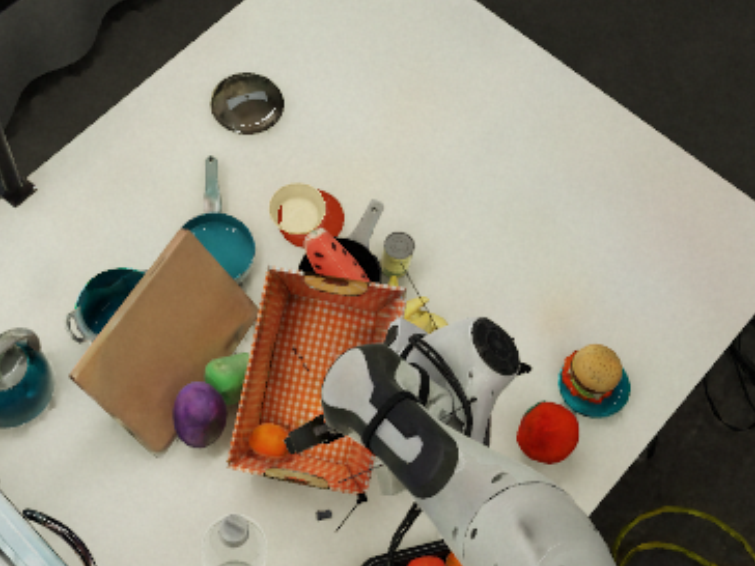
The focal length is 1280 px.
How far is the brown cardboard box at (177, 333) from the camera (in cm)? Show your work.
Physical span: about 25.1 cm
Opposite edges: (113, 418), (225, 271)
Apparent span = sqrt((225 - 113)^2 + (418 - 271)^2) = 185 px
Depth = focal length * physical span / apparent span = 1280 * 25.1 / 185 = 173.7 cm
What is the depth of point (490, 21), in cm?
204.4
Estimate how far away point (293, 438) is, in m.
1.502
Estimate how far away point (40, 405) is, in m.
1.676
